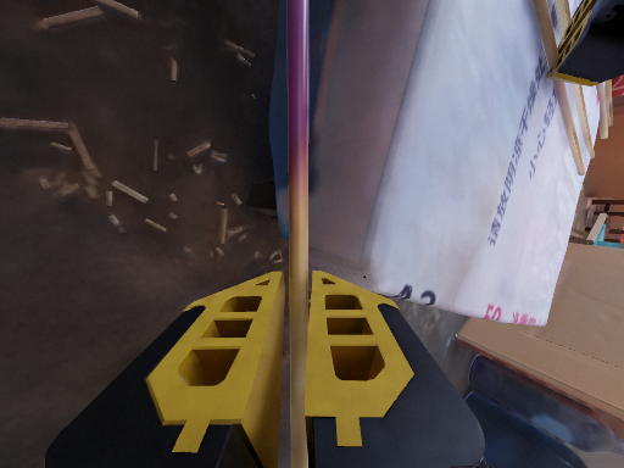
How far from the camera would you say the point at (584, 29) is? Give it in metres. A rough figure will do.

The camera is 0.18 m from the point at (584, 29).

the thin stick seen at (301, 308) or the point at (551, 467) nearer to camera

The thin stick seen at (301, 308), it seems.

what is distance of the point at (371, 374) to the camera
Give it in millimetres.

Around 57 mm.

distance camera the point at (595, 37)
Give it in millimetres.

About 170 mm from the camera.

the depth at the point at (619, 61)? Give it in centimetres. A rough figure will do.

Around 18 cm.

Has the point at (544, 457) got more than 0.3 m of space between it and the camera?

yep

